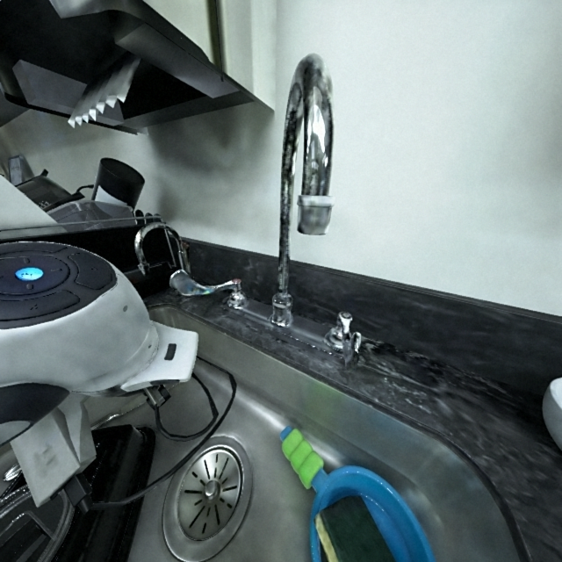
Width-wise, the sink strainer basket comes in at 8.3 centimeters.
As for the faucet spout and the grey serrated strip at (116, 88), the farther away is the grey serrated strip.
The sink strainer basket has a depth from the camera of 27.3 centimeters.
